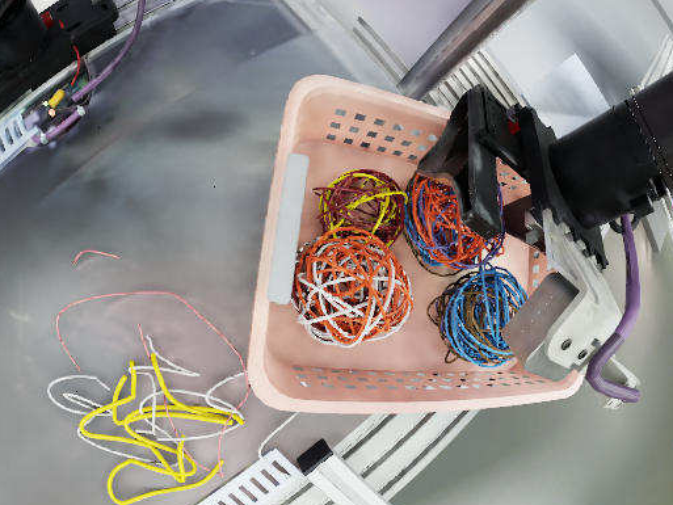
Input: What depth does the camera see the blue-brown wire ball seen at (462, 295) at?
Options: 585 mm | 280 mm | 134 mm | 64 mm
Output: 280 mm
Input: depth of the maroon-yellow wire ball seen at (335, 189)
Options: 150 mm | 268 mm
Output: 268 mm
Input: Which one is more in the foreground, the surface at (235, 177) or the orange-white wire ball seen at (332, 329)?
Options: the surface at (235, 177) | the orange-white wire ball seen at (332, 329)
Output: the orange-white wire ball seen at (332, 329)
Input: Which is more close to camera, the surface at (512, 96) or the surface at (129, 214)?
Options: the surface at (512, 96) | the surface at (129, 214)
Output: the surface at (129, 214)
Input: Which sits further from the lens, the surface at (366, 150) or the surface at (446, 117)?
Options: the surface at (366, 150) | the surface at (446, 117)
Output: the surface at (366, 150)
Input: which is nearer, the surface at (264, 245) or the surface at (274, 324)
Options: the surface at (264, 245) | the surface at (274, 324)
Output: the surface at (264, 245)
